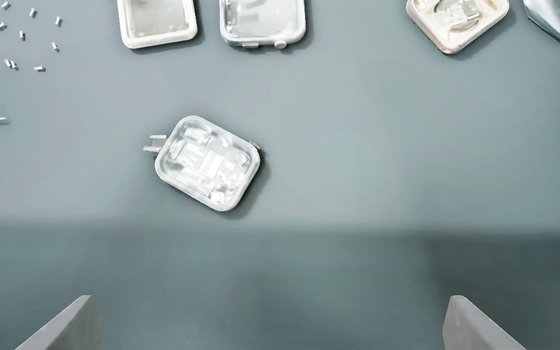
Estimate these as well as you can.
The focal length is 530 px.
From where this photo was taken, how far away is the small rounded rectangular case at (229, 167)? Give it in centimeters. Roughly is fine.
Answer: 26 centimeters.
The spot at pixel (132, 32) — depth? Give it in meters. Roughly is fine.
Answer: 0.27 meters.
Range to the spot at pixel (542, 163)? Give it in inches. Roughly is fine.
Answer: 10 inches.
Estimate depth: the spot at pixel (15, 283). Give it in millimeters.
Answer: 262 millimeters.
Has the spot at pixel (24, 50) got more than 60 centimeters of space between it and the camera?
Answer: Nope.
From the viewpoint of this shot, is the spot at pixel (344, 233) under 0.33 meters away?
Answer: Yep.
